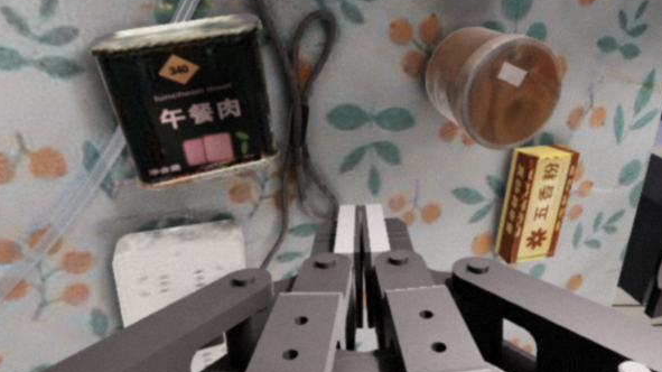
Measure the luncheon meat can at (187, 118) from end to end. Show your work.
Real span ≈ 9.6 cm
Opposite edges: (172, 24), (198, 180)
Apparent span = √((198 - 172)² + (180 - 24)²) = 158 px
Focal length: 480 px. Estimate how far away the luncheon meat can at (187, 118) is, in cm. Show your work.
Depth = focal length × real span / apparent span = 480 × 9.6 / 158 = 29.2 cm
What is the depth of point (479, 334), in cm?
10.7
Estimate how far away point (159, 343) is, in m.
0.09
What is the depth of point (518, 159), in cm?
44.5
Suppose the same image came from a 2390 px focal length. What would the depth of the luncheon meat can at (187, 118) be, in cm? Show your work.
Depth = focal length × real span / apparent span = 2390 × 9.6 / 158 = 145.2 cm
